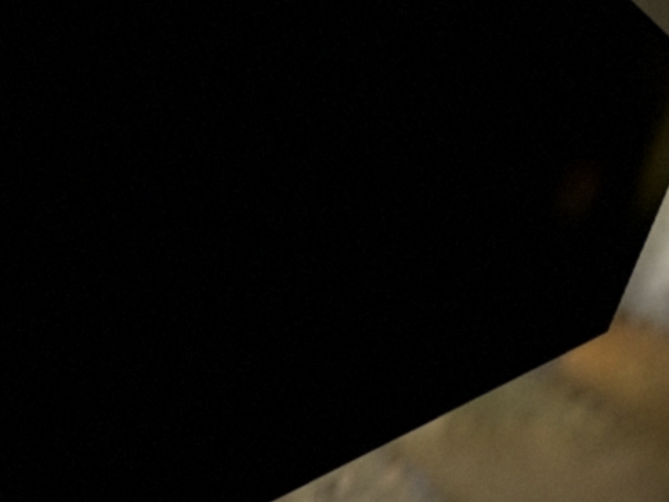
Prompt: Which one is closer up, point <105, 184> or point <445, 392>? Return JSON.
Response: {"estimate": "point <105, 184>"}

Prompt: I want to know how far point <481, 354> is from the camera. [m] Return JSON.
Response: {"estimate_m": 2.84}

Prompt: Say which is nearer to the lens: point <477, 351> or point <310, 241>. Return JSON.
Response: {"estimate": "point <310, 241>"}

